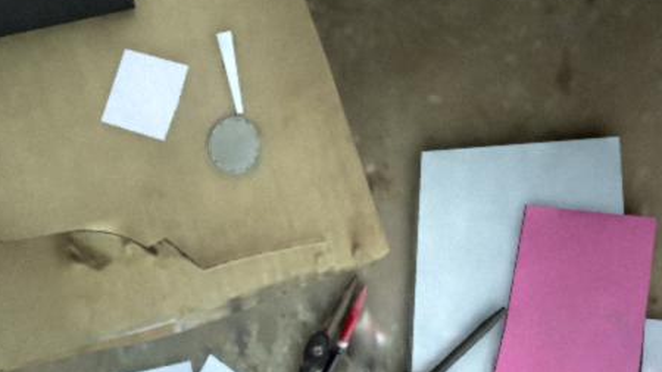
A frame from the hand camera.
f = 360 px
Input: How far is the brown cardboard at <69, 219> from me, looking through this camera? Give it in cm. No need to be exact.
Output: The brown cardboard at <69, 219> sits about 16cm away.
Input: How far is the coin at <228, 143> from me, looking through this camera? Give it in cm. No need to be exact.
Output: The coin at <228, 143> sits about 17cm away.
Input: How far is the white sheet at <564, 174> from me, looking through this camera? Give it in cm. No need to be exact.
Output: The white sheet at <564, 174> sits about 21cm away.
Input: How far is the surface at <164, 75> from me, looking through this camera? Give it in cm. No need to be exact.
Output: The surface at <164, 75> sits about 16cm away.
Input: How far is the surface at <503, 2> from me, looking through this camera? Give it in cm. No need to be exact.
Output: The surface at <503, 2> sits about 21cm away.
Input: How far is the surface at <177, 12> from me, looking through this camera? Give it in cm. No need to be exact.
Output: The surface at <177, 12> sits about 16cm away.
